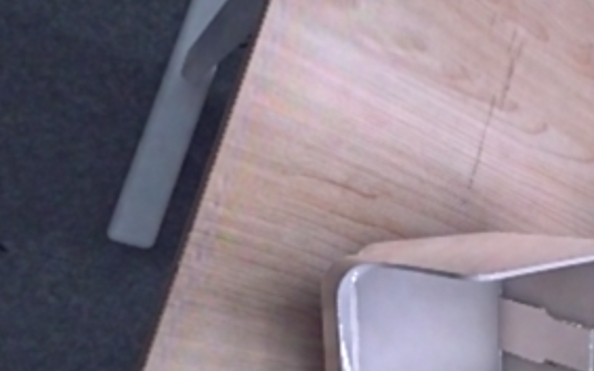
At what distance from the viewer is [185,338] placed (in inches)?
8.79

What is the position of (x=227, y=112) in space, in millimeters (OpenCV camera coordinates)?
(-30, -34, 241)

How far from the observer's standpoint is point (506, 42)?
298 mm

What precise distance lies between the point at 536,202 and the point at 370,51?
164mm

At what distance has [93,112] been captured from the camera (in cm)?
78.9

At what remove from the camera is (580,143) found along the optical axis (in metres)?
0.328

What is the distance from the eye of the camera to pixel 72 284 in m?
0.774

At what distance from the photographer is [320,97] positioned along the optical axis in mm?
249

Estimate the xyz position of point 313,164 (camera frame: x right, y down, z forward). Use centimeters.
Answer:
(1.2, -1.0, 24.7)

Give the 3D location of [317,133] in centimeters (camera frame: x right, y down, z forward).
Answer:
(1.4, -2.6, 24.8)

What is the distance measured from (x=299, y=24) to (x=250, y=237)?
0.109m

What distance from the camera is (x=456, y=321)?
0.277 metres

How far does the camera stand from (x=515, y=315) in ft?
0.907

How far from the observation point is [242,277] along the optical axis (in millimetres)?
233
